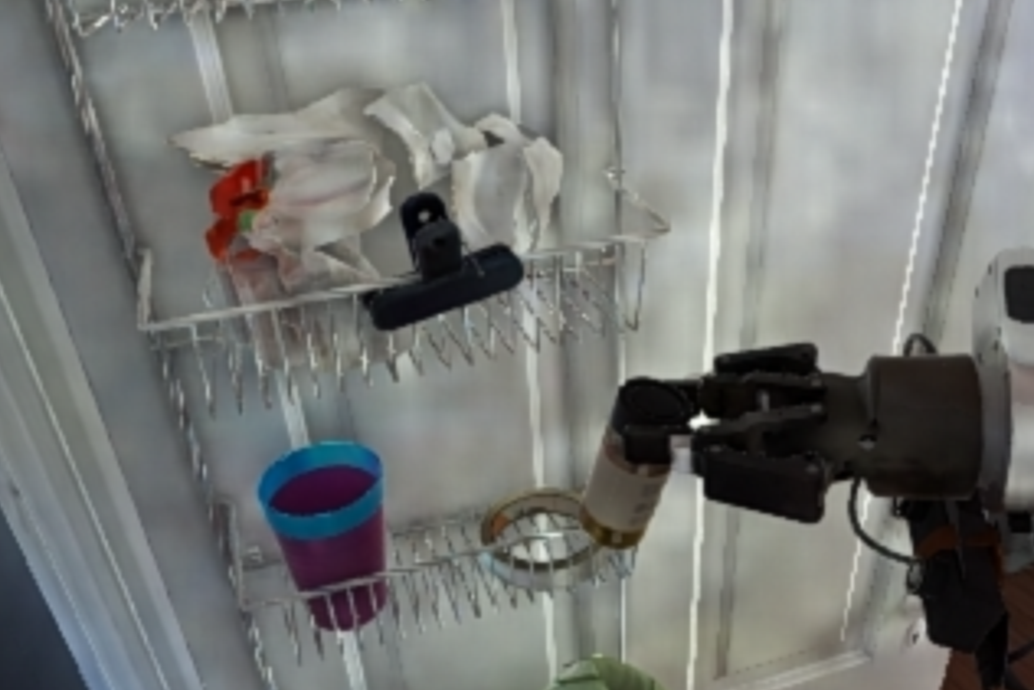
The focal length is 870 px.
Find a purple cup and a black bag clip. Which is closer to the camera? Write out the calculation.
Purple cup: at (302, 505), depth: about 59.2 cm
Black bag clip: at (443, 269), depth: about 43.9 cm
Comparison: 43.9 < 59.2
Closer: black bag clip
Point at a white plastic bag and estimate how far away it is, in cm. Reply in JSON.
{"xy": [302, 233], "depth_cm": 44.9}
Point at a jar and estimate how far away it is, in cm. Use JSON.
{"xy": [613, 488], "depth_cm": 49.8}
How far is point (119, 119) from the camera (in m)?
0.483
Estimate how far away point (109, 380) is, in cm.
55.4
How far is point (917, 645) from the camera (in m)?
0.963
